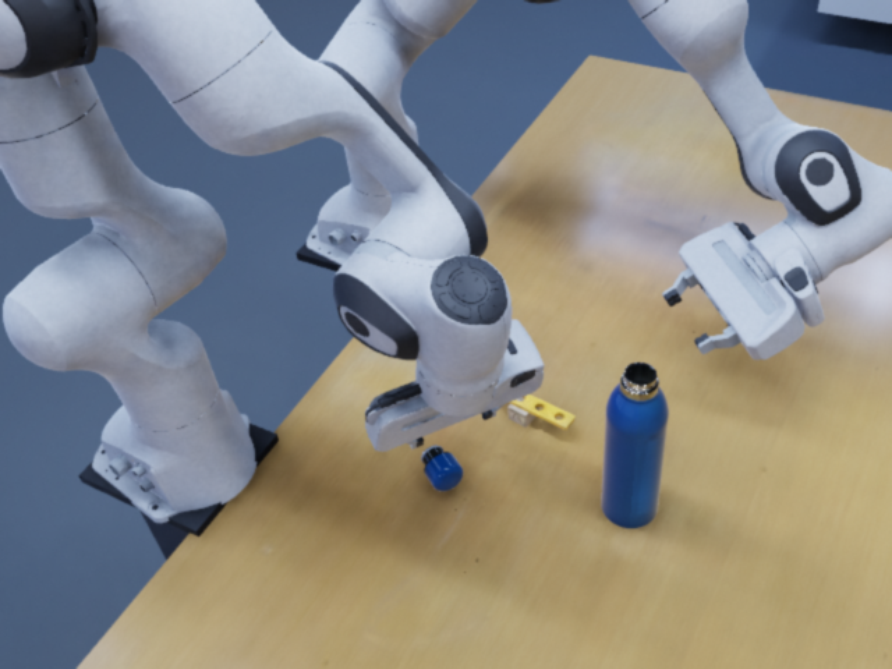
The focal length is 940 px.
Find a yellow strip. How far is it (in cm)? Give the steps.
Pixel: (570, 418)
Opposite edges: (522, 400), (571, 423)
Size in pixels = sqrt((571 - 522)^2 + (423 - 400)^2) = 54 px
True size ≈ 7.4 cm
Depth = focal length * true size / size in pixels = 940 * 7.4 / 54 = 128.8 cm
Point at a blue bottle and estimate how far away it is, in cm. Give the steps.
Pixel: (630, 435)
Opposite edges: (603, 443), (664, 446)
Size in pixels = sqrt((664 - 603)^2 + (446 - 443)^2) = 61 px
True size ≈ 6.6 cm
Depth = focal length * true size / size in pixels = 940 * 6.6 / 61 = 101.7 cm
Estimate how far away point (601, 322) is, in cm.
137.8
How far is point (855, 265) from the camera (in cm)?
141.9
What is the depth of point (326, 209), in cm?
150.4
